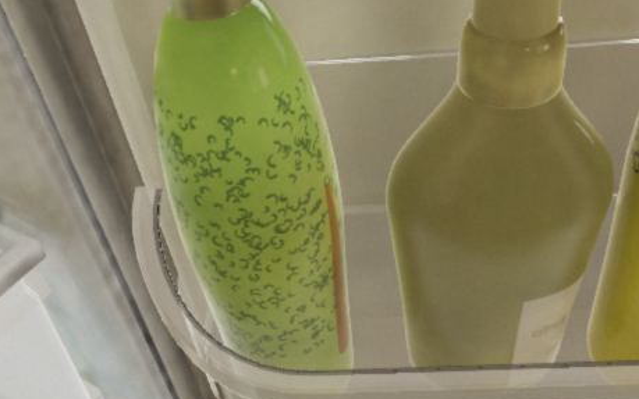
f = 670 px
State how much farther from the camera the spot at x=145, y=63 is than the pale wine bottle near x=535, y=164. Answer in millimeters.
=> Looks like 70 millimeters.
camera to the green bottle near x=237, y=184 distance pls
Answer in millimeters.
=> About 230 millimeters.
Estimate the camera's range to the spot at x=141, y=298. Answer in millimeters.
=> The depth is 547 millimeters.
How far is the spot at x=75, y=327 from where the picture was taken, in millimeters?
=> Roughly 659 millimeters.
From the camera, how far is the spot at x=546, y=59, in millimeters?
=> Around 213 millimeters.
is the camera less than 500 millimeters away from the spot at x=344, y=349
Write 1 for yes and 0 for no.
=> 1
